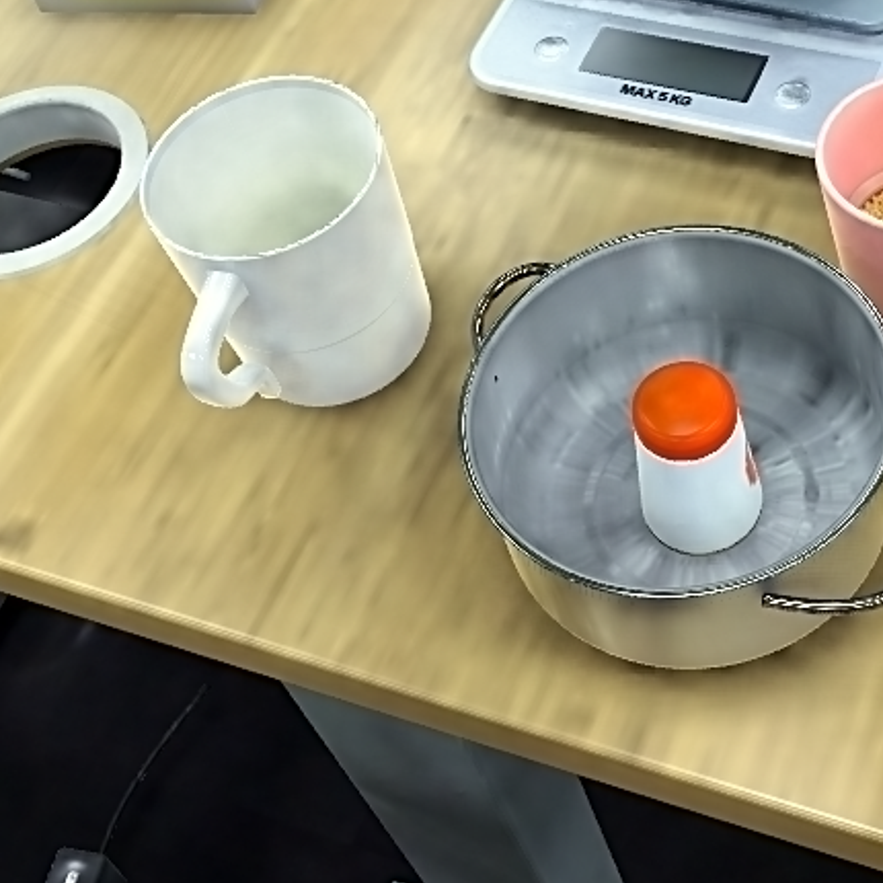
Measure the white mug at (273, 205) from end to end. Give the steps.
Actual span: about 10.4 cm
Edges: (244, 82), (322, 406)
Span in the image = sqrt((322 - 244)^2 + (406 - 82)^2) = 333 px
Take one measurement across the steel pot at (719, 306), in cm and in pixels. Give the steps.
Actual span: about 12.7 cm
Edges: (636, 232), (744, 661)
Span in the image = sqrt((744 - 636)^2 + (661 - 232)^2) = 442 px
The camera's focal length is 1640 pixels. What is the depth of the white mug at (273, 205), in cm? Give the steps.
Depth = focal length * actual span / span in the image = 1640 * 10.4 / 333 = 51.2 cm
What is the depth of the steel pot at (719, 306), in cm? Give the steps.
Depth = focal length * actual span / span in the image = 1640 * 12.7 / 442 = 47.1 cm
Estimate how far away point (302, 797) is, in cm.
123.9
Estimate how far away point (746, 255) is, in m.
0.48
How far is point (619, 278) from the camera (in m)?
0.49
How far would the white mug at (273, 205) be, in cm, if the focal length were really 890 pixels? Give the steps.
Depth = focal length * actual span / span in the image = 890 * 10.4 / 333 = 27.8 cm
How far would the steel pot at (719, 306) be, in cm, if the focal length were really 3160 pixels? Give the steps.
Depth = focal length * actual span / span in the image = 3160 * 12.7 / 442 = 90.8 cm
